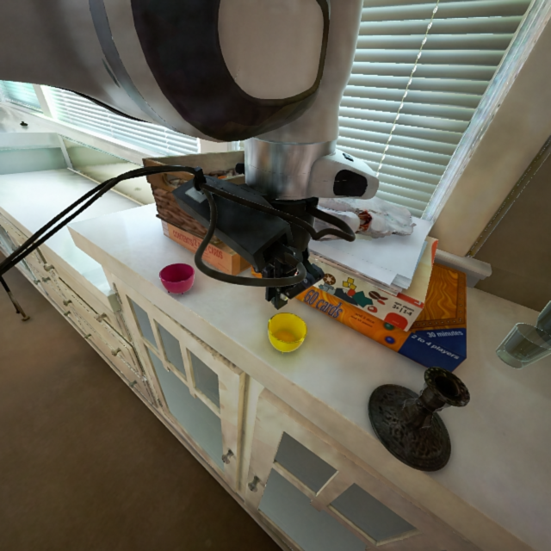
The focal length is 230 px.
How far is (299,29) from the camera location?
116 mm

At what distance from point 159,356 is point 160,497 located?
0.751 meters

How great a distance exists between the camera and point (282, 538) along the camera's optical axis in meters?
0.835

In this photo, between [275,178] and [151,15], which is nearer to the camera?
[151,15]

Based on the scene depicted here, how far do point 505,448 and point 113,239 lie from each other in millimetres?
757

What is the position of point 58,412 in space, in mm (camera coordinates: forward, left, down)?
(1184, 1103, 699)

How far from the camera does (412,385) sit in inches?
12.87

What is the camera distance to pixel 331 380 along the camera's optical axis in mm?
320

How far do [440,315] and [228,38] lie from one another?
0.429 m

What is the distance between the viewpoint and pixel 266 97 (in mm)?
122

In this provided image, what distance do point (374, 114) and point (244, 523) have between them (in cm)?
146.9

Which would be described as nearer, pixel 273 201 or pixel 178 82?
pixel 178 82

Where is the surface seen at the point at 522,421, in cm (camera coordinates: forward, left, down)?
(30.3, -32.2, 19.0)

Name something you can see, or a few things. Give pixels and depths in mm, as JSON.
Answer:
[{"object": "small glass", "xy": [522, 339], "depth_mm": 346}, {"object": "pink cup", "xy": [173, 276], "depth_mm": 442}, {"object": "dark candle holder", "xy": [418, 417], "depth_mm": 256}]

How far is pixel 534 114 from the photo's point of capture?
1.209ft

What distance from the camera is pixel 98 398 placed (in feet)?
4.127

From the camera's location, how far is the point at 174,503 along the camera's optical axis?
0.971m

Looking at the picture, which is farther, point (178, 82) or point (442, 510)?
point (442, 510)
